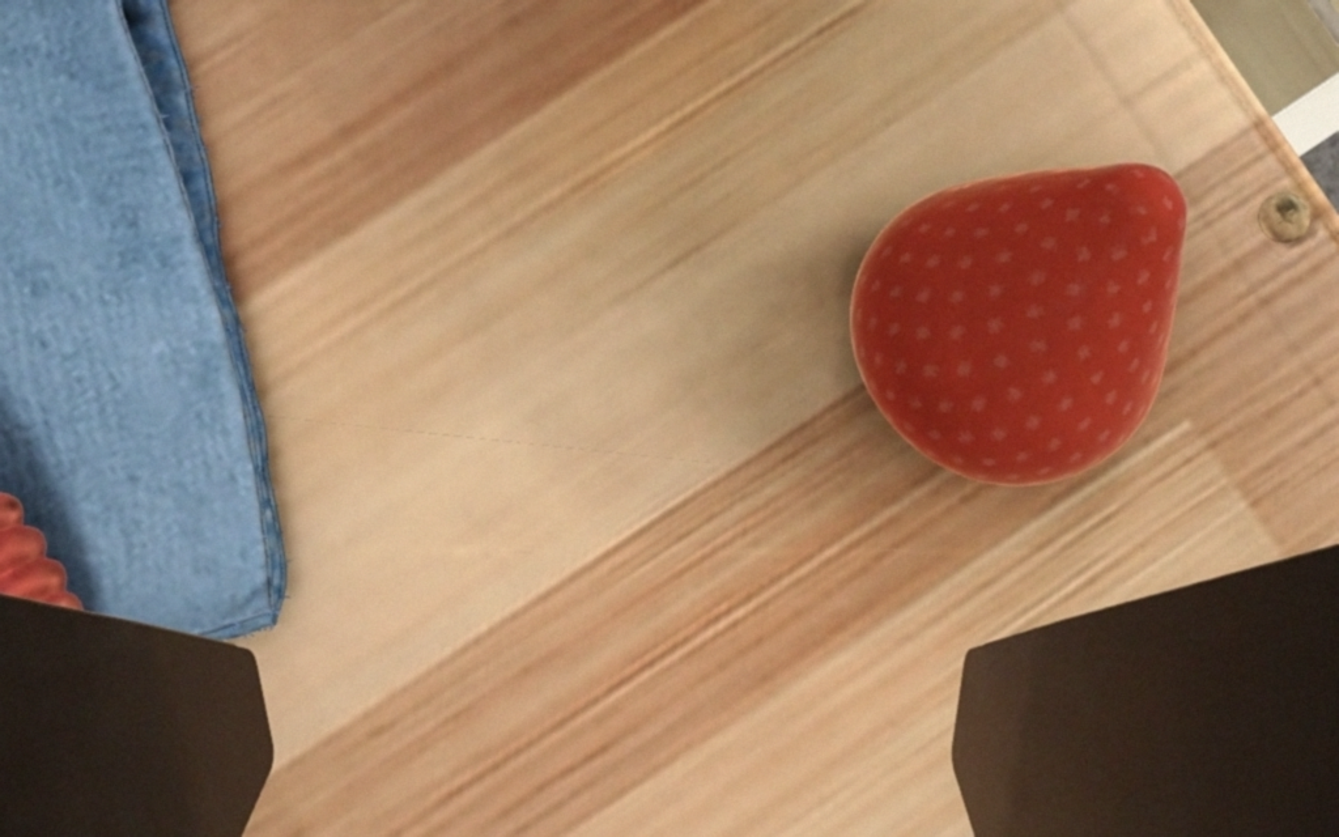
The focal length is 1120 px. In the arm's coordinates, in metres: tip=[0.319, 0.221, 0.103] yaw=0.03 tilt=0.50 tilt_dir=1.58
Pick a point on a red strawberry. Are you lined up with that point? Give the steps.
Red strawberry: at (1020, 311)
Spot straight below the gripper: (631, 596)
Error right in the picture ≈ 0.045 m
Error up in the picture ≈ 0.037 m
Picture right, in the arm's axes = (cos(yaw), sin(yaw)) = (cos(0.03), sin(0.03)) = (1.000, 0.030)
Picture up, in the arm's axes = (-sin(yaw), cos(yaw)) = (-0.030, 1.000)
Move = error right × picture right + error up × picture up = 0.045 × (1.000, 0.030) + 0.037 × (-0.030, 1.000) = (0.044, 0.038) m
Target = tip + move = (0.319, 0.221) + (0.044, 0.038) = (0.363, 0.259) m
Distance to move = √(0.044² + 0.038²) = 0.058 m
Lined up (within 0.02 m)? 0.058 ≥ 0.02, so no
